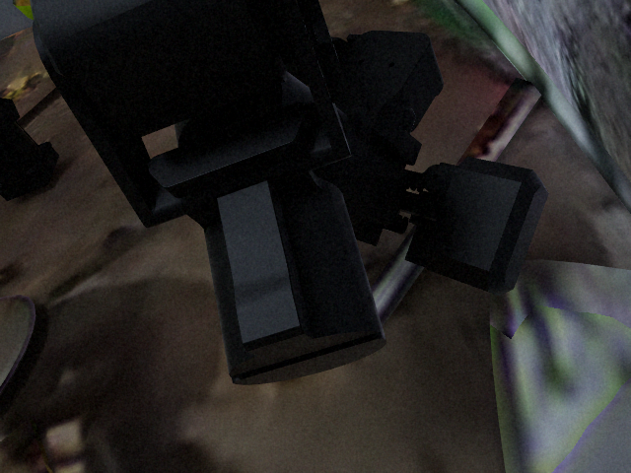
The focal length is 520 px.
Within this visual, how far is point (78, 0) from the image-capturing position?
5.44 inches

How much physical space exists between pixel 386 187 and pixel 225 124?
0.097 metres

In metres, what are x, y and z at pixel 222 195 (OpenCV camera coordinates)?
(-0.031, -0.014, 0.176)

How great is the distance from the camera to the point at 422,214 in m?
0.271

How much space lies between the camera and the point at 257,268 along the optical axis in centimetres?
16.3

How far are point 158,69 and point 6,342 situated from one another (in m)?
0.410

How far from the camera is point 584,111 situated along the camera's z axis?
1.167 feet

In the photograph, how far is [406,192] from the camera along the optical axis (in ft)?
0.916

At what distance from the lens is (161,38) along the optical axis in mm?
139

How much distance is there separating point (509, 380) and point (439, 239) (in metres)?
0.088

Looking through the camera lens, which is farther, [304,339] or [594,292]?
[594,292]

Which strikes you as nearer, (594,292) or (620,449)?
(620,449)

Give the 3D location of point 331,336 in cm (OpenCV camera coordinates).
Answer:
(0.5, 3.2, 16.5)

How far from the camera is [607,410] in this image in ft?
0.852

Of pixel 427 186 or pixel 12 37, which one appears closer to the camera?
pixel 427 186

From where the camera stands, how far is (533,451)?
26.2 centimetres

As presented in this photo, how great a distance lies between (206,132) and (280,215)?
5.9cm
